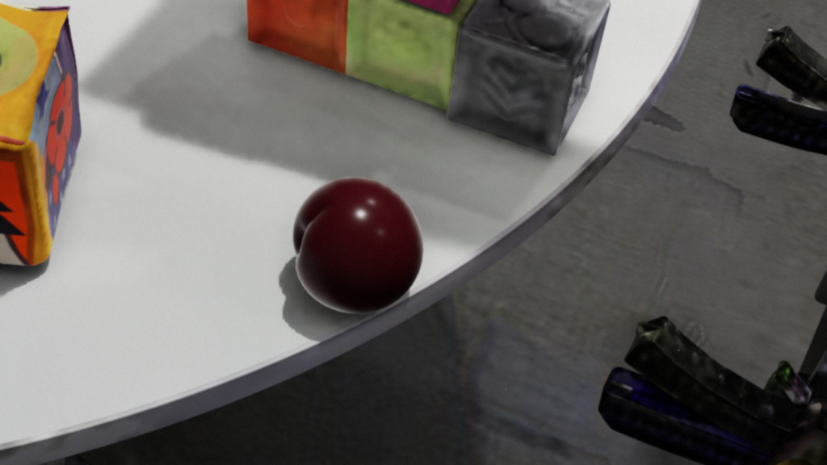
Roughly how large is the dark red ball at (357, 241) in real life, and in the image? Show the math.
Real size ~ 5.3 cm
Endpoints: (357, 176), (357, 313)
Apparent size = 313 - 176 = 137 px
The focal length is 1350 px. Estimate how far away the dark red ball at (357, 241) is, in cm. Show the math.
Depth = focal length * real size / apparent size = 1350 * 5.3 / 137 = 52.2 cm
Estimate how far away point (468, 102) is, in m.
0.62
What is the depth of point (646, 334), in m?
0.57
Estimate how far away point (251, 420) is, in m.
1.39
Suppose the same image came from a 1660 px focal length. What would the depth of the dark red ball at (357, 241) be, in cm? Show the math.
Depth = focal length * real size / apparent size = 1660 * 5.3 / 137 = 64.2 cm
